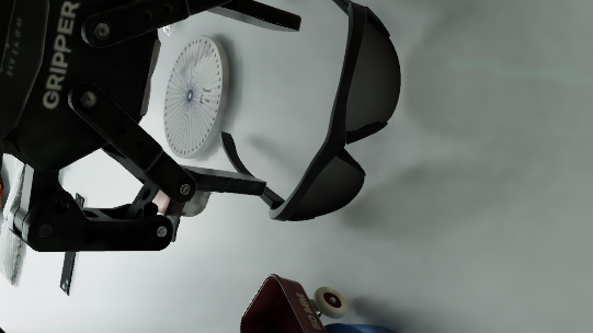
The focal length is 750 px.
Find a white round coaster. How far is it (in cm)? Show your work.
Location: (184, 122)
Edge pixels: (184, 158), (208, 36)
Size in pixels = √((208 − 184)² + (158 − 36)²) = 124 px
Actual size ≈ 10.2 cm
Depth = focal length × actual size / size in pixels = 750 × 10.2 / 124 = 61.7 cm
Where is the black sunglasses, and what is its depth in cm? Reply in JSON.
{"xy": [365, 72], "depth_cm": 39.8}
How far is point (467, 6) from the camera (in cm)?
38.4
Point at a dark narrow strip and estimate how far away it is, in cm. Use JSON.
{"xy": [67, 270], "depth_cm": 83.0}
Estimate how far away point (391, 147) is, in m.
0.416
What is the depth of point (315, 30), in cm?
49.6
